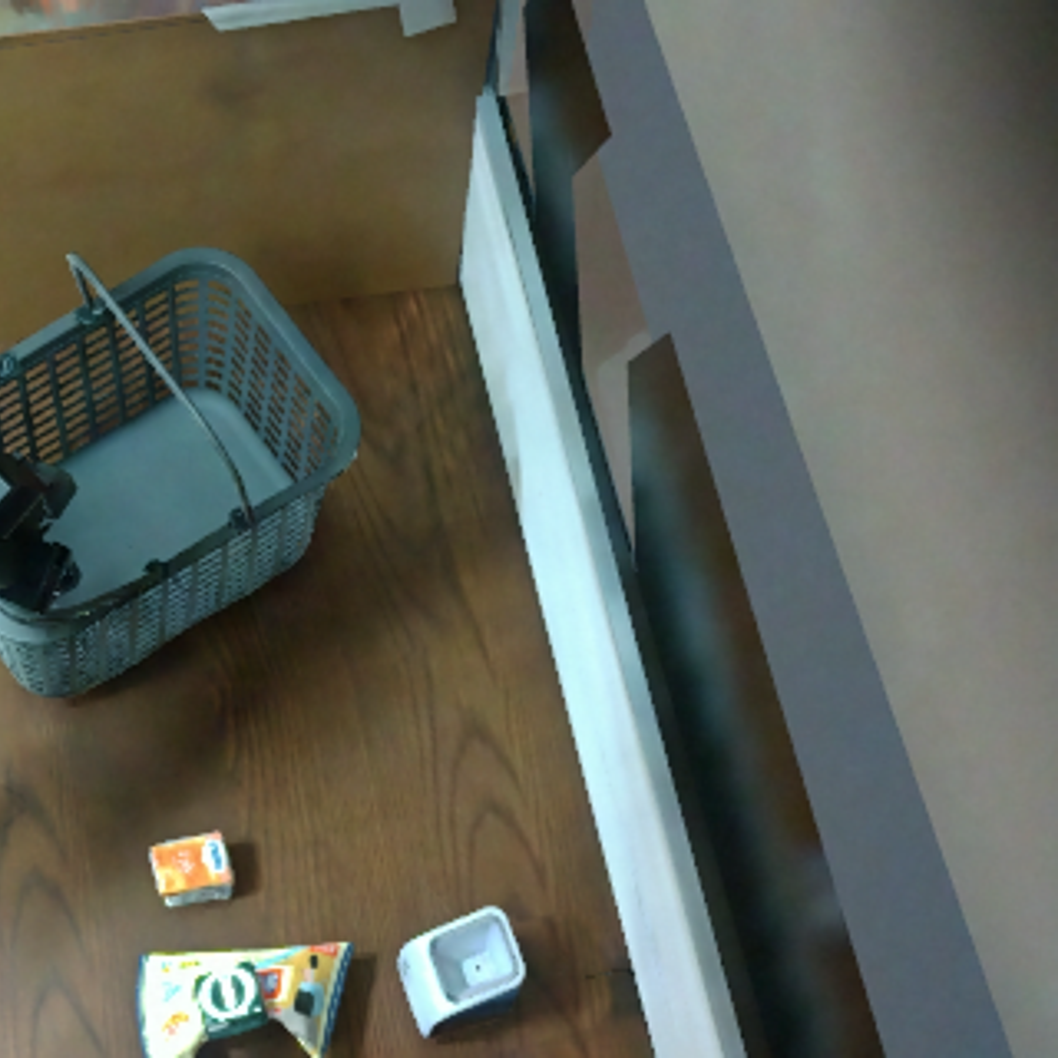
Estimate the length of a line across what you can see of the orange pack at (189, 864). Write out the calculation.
Actual size ≈ 7.4 cm
Endpoints: (155, 872), (227, 857)
Size in the image = √((227 − 155)² + (872 − 857)²) = 74 px
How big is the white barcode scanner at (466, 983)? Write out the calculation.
Actual size ≈ 10.5 cm
Endpoints: (446, 923), (480, 1024)
Size in the image = √((480 − 446)² + (1024 − 923)²) = 107 px
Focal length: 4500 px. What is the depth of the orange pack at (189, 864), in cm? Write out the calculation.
Depth = focal length × actual size / size in the image = 4500 × 7.4 / 74 = 450.0 cm
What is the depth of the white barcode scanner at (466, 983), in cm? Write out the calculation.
Depth = focal length × actual size / size in the image = 4500 × 10.5 / 107 = 441.6 cm
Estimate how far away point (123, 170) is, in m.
4.525
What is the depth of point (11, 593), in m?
4.201
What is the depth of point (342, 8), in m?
4.302
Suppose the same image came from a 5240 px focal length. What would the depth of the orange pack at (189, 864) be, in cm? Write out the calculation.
Depth = focal length × actual size / size in the image = 5240 × 7.4 / 74 = 524.0 cm
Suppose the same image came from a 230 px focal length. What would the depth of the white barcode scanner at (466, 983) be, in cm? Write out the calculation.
Depth = focal length × actual size / size in the image = 230 × 10.5 / 107 = 22.6 cm
